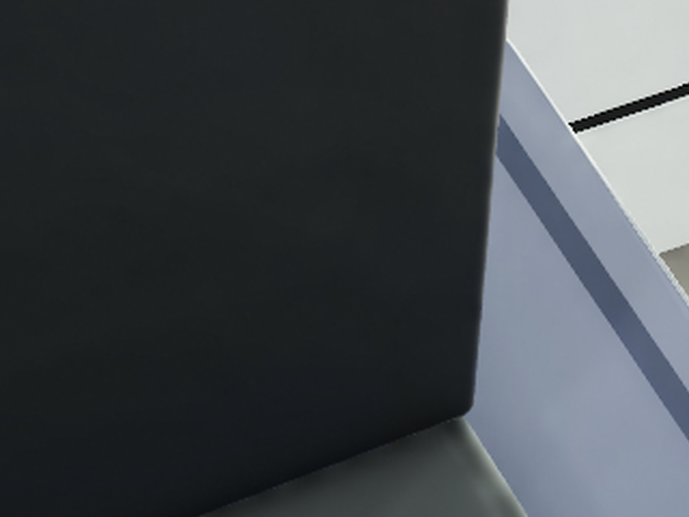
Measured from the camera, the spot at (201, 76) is 66 centimeters away.
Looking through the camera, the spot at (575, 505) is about 80 centimeters away.
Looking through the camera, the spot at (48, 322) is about 68 centimeters away.
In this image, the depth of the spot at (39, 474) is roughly 71 centimeters.
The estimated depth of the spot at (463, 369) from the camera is 76 centimeters.
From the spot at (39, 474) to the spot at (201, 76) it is 10 centimeters.
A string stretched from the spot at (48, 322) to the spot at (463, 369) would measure 11 centimeters.
